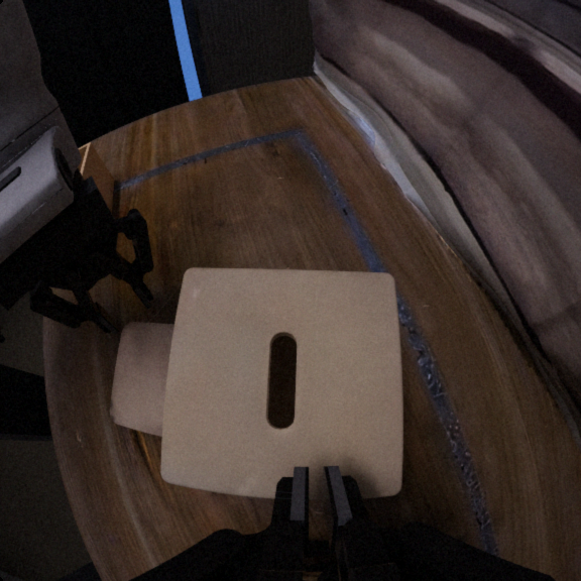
Where is the spot at 397,399 left-right relative to the gripper fingers, and how far in centimeters?
Right: 5.3 cm.
Are my finger tips less than 5.1 cm off from the pale wooden box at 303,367? Return a boolean.
False
Right or left: which way to slide the gripper toward the spot at 175,227?
Left.
What left/right and up/down correction puts the spot at 130,528 dead ahead of the jaws in centimeters?
Left: 19.3 cm; down: 17.5 cm.
